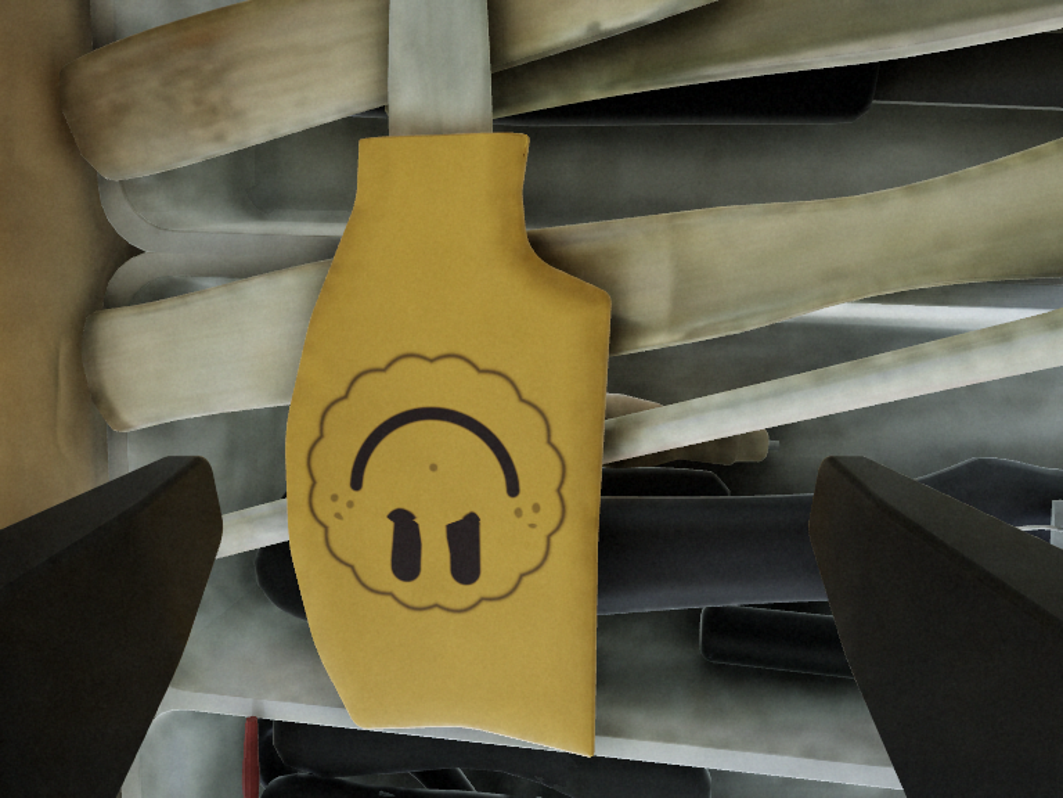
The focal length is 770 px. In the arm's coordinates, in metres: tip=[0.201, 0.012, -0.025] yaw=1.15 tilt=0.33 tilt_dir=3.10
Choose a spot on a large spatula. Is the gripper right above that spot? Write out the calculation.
Large spatula: at (402, 578)
Spot straight below the gripper: (557, 422)
Error right in the image ~ -0.029 m
Error up in the image ~ -0.031 m
Image right, in the arm's axes = (cos(yaw), sin(yaw)) = (cos(1.15), sin(1.15)) = (0.408, 0.913)
Image up, in the arm's axes = (-sin(yaw), cos(yaw)) = (-0.913, 0.408)
Move = error right * image right + error up * image up = -0.029 * (0.408, 0.913) + (-0.031) * (-0.913, 0.408) = (0.016, -0.039) m
Target = tip + move = (0.201, 0.012) + (0.016, -0.039) = (0.217, -0.027) m
Distance to move = sqrt(0.016**2 + (-0.039)**2) = 0.042 m
Lined up (within 0.02 m)? 0.042 >= 0.02, so no
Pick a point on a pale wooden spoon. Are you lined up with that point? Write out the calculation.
Pale wooden spoon: at (840, 388)
Spot straight below the gripper: (557, 422)
Error right in the image ~ 0.050 m
Error up in the image ~ 0.007 m
Image right, in the arm's axes = (cos(yaw), sin(yaw)) = (cos(1.15), sin(1.15)) = (0.408, 0.913)
Image up, in the arm's axes = (-sin(yaw), cos(yaw)) = (-0.913, 0.408)
Move = error right * image right + error up * image up = 0.050 * (0.408, 0.913) + 0.007 * (-0.913, 0.408) = (0.014, 0.049) m
Target = tip + move = (0.201, 0.012) + (0.014, 0.049) = (0.215, 0.061) m
Distance to move = sqrt(0.014**2 + 0.049**2) = 0.051 m
Lined up (within 0.02 m)? 0.051 >= 0.02, so no
